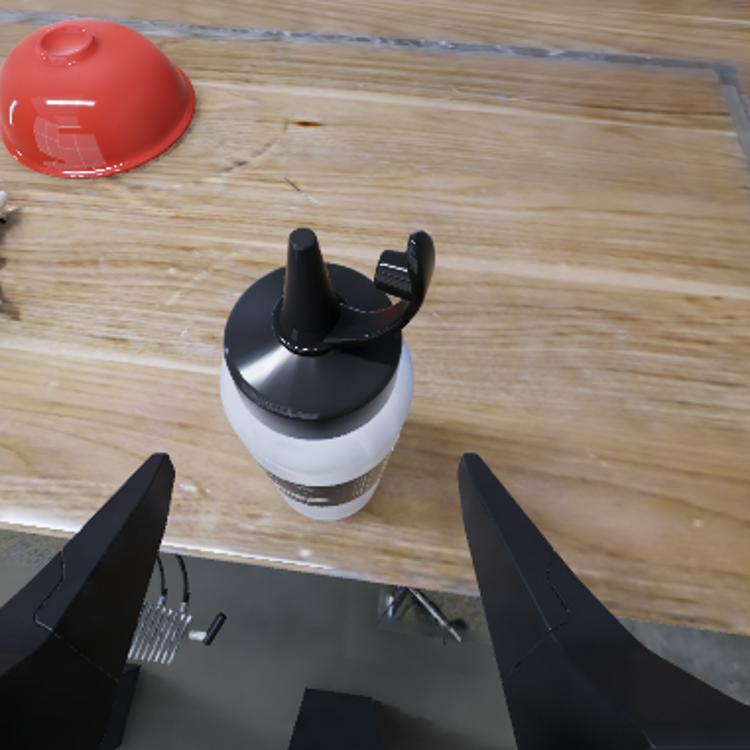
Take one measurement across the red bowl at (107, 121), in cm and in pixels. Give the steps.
Physical size: about 13.1 cm
Edges: (87, 17), (104, 176)
Apparent size = sqrt((104 - 87)^2 + (176 - 17)^2) = 160 px
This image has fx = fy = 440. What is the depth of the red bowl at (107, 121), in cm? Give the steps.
Depth = focal length * physical size / apparent size = 440 * 13.1 / 160 = 36.0 cm
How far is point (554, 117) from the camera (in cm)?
39.2
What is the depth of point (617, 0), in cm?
46.6
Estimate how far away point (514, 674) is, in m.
0.102
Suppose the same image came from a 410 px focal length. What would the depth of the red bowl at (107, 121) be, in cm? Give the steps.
Depth = focal length * physical size / apparent size = 410 * 13.1 / 160 = 33.6 cm
